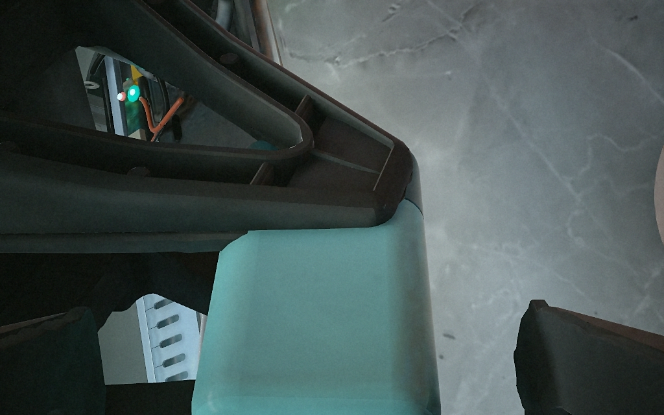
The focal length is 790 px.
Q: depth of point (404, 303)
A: From where the picture was taken, point (404, 303) is about 0.088 metres away.
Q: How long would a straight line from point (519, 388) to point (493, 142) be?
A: The distance separating point (519, 388) and point (493, 142) is roughly 0.246 metres.
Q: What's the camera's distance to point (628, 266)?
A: In camera coordinates, point (628, 266) has a depth of 0.299 metres.
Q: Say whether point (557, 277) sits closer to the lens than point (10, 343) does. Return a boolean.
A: False
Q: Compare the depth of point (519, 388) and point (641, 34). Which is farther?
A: When point (519, 388) and point (641, 34) are compared by camera distance, the farther is point (641, 34).
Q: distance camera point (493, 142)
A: The distance from the camera to point (493, 142) is 0.339 metres.
